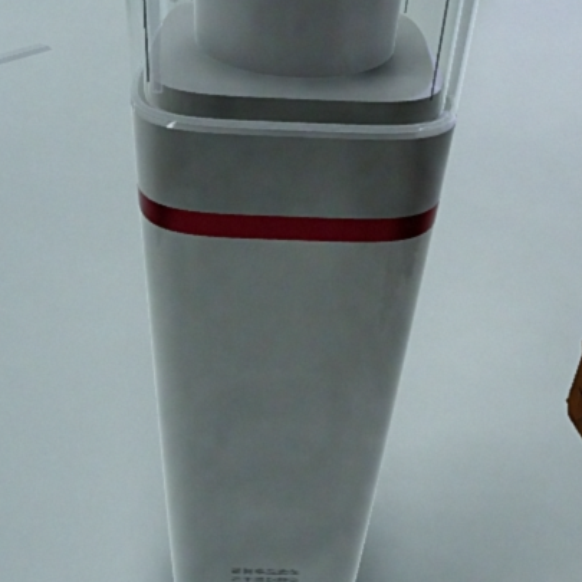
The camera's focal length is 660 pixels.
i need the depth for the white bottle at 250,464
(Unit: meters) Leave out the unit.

0.077

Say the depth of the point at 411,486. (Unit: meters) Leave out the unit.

0.134

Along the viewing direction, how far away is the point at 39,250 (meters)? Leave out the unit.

0.187

